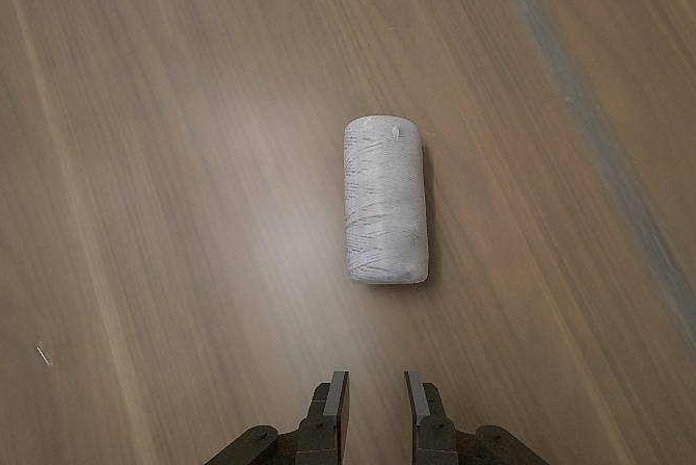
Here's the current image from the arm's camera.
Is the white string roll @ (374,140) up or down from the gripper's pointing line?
The gripper should go up.

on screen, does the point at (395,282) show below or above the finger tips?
The point at (395,282) appears above the finger tips in the image.

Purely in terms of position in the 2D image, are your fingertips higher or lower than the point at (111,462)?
The fingertips are higher in the 2D image.

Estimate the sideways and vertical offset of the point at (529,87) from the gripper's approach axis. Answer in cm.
Shift 10.7 centimeters right and 15.4 centimeters up.

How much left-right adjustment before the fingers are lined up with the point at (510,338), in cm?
Roughly 8.6 centimeters right for the point at (510,338).

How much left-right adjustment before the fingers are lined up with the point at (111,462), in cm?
Roughly 17.1 centimeters left for the point at (111,462).

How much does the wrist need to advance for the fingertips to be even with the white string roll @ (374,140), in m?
Approximately 0.076 meters.

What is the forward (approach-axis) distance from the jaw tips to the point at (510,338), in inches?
3.5 inches more.

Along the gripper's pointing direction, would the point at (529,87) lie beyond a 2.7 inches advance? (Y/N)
Y.

